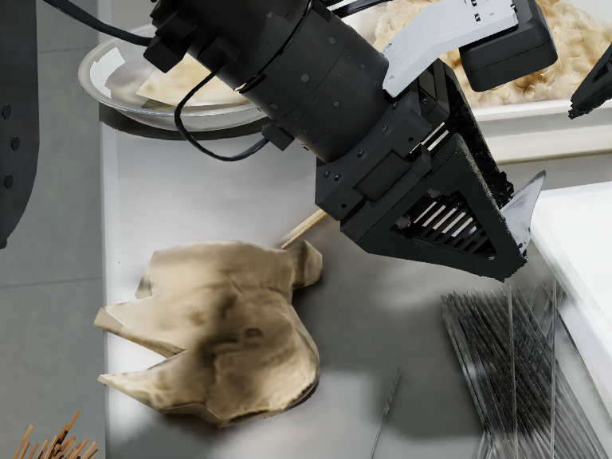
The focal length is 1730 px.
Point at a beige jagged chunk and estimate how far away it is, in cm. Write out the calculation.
Location: (214, 327)
Edge pixels: (116, 335), (308, 332)
Size in the image = sqrt((308 - 116)^2 + (335 - 332)^2) = 192 px
Real size: about 12.7 cm
Depth = focal length * real size / size in the image = 1730 * 12.7 / 192 = 114.4 cm
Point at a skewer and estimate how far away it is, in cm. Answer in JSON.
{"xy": [552, 418], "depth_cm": 101.2}
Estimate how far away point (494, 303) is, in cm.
114.4
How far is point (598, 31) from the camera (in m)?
1.385
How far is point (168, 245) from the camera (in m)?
1.238
